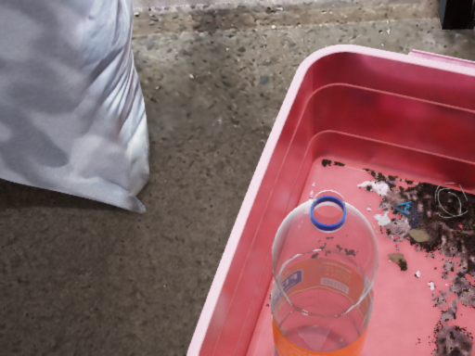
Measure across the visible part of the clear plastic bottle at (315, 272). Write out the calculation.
Real size ≈ 9.1 cm
Endpoints: (272, 271), (375, 275)
Size in the image = √((375 − 272)² + (275 − 271)²) = 103 px
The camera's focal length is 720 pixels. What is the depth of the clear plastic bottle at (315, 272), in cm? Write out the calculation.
Depth = focal length × real size ÷ size in the image = 720 × 9.1 ÷ 103 = 63.6 cm
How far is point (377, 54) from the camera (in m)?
0.875
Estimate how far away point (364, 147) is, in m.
1.008
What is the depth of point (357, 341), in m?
0.730
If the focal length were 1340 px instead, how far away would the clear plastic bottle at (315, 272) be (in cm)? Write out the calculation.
Depth = focal length × real size ÷ size in the image = 1340 × 9.1 ÷ 103 = 118.4 cm
